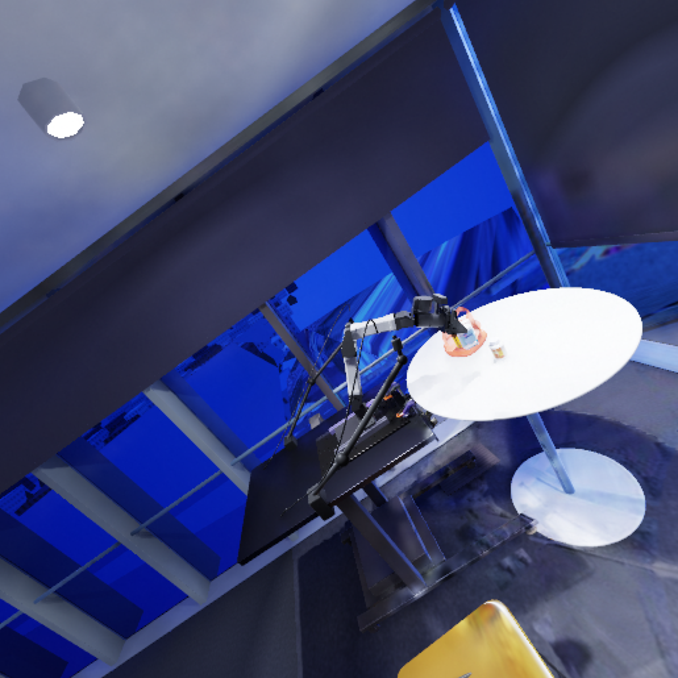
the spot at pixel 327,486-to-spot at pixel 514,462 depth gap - 0.8 metres
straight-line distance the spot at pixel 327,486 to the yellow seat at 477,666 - 0.7 metres
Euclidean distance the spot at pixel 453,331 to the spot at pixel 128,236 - 2.0 metres
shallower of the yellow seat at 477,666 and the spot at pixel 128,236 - the yellow seat at 477,666
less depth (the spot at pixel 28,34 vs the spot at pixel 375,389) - the spot at pixel 28,34
